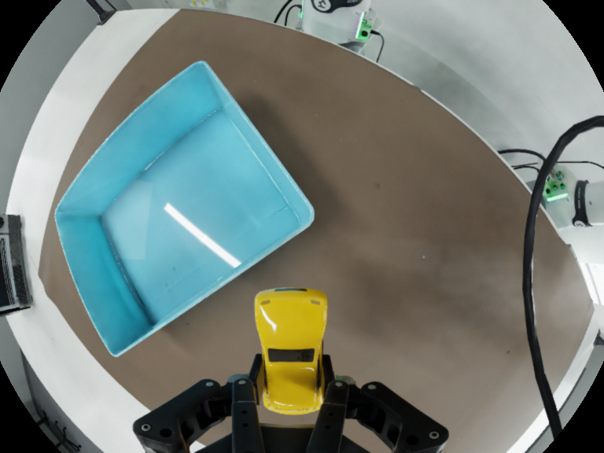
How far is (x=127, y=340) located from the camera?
0.749 feet

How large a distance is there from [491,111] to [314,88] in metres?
0.97

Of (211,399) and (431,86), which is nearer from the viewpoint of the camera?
(211,399)

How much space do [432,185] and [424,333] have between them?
224mm

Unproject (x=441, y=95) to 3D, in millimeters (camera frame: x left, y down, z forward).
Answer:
(-675, -633, 830)

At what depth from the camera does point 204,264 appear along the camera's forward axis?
11.50 inches

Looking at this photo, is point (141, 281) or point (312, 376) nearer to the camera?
point (312, 376)

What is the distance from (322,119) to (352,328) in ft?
0.98

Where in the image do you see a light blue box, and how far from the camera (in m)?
[221,195], 0.295 m

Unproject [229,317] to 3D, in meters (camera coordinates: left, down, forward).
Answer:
(0.103, 0.128, 0.294)

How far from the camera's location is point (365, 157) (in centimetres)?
29.9

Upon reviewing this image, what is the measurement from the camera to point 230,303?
0.29m

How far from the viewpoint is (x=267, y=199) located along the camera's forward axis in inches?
11.58

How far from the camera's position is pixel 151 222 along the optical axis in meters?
0.30

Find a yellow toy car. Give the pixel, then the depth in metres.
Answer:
(281, 338), 0.129 metres

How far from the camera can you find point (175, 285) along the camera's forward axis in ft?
0.96

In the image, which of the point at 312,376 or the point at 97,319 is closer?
the point at 312,376

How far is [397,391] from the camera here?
285mm

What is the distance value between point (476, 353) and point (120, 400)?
756mm
